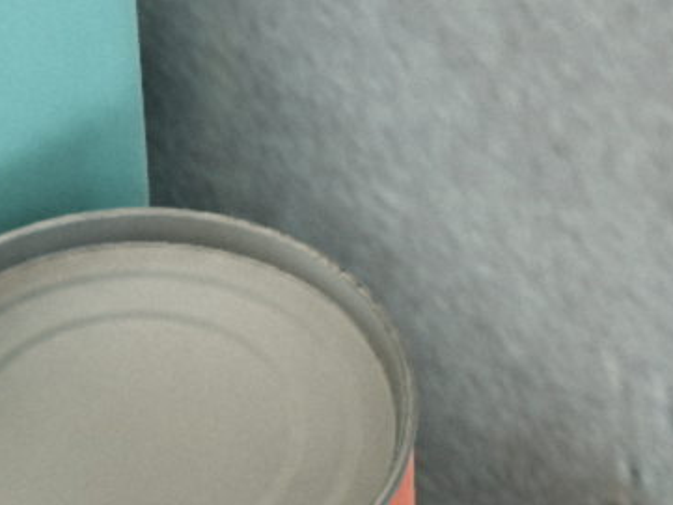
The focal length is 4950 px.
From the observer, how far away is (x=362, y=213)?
574mm

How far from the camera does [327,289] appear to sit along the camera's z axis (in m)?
0.542

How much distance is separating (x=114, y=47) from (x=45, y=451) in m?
0.058

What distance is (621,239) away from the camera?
1.750ft

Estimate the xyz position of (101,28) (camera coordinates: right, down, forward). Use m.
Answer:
(-0.027, -0.025, 0.561)

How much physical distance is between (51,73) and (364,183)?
0.039 m

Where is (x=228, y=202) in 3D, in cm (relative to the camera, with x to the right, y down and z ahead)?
(-1.3, -0.6, 59.7)

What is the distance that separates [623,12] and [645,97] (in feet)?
0.034

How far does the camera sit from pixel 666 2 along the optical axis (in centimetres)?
50.3

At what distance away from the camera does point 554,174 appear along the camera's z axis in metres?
0.537

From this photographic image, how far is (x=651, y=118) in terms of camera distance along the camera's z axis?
20.34 inches

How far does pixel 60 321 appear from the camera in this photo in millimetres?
542

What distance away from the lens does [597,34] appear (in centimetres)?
51.6

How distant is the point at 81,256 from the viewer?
21.61 inches

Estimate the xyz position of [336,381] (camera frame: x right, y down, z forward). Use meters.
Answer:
(0.000, 0.014, 0.534)
